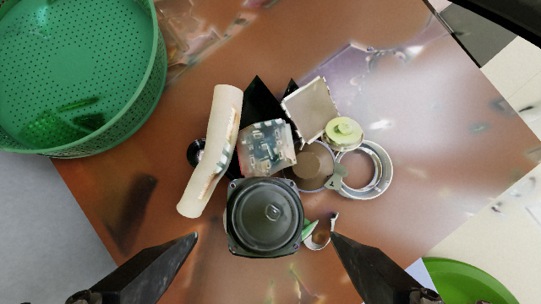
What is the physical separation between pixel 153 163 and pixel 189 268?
0.153m

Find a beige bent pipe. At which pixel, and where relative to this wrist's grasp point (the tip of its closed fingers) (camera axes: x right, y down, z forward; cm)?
[199,193], offset (-7.0, -1.7, 4.0)

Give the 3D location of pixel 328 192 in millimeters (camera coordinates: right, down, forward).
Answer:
(81, 56, 222)

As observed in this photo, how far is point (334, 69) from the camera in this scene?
0.233 m

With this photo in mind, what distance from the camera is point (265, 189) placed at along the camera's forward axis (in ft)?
0.555

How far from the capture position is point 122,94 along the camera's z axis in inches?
8.88

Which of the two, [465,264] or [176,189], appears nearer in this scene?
[176,189]

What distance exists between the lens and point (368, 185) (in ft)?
0.714

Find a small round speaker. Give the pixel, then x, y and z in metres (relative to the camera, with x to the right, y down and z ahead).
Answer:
(309,171), at (0.045, 0.023, 0.180)

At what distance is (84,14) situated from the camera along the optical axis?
233 millimetres

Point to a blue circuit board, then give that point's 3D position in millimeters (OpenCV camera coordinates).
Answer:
(260,143), at (-11, -10, 186)

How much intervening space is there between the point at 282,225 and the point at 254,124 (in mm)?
115

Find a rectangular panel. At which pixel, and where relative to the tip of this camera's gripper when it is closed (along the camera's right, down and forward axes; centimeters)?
(315, 100), offset (6.3, -12.7, 8.0)

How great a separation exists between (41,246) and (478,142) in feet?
2.118

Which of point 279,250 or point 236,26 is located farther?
point 236,26

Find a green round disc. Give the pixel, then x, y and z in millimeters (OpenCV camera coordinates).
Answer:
(344, 134), at (93, -22, 200)

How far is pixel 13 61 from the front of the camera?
228 millimetres

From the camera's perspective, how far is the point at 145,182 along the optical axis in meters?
0.222

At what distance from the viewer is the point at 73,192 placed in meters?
0.221

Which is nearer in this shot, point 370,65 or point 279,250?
point 279,250

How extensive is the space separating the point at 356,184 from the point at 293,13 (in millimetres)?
268

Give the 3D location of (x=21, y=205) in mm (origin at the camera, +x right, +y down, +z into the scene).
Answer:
(-372, 80, 236)

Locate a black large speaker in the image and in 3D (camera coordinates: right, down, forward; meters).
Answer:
(250, 213), at (-0.021, 0.065, 0.168)
